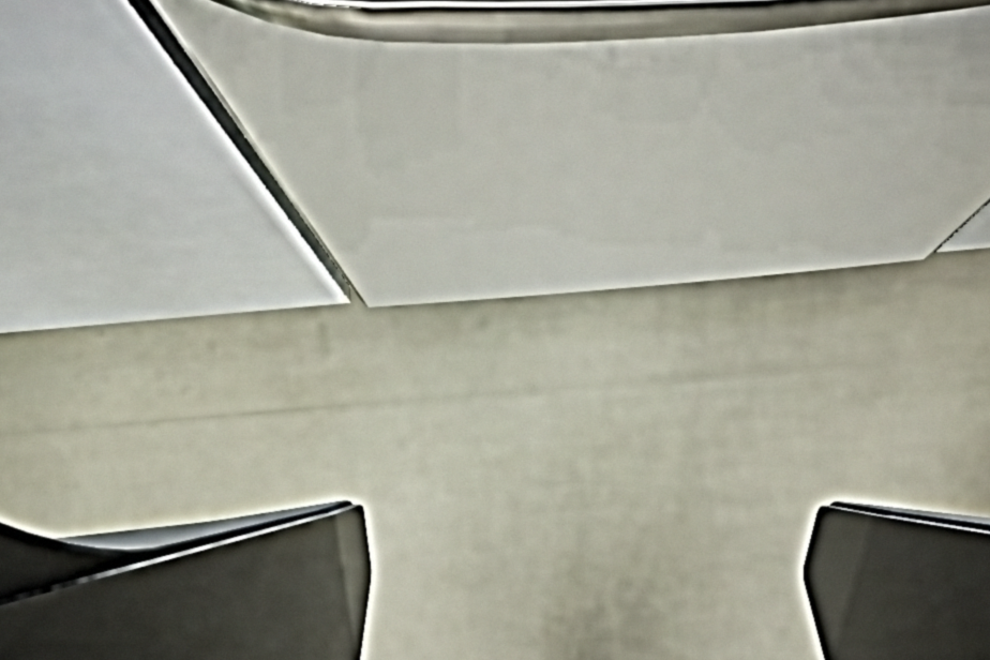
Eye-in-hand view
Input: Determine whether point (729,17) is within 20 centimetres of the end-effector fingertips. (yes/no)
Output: No.
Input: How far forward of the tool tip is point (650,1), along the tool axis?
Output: Around 38.9 centimetres.
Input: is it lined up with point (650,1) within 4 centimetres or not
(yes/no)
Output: No.
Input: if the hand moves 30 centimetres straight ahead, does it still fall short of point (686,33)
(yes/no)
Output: Yes.
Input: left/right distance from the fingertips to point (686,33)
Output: Right: 6.8 centimetres.
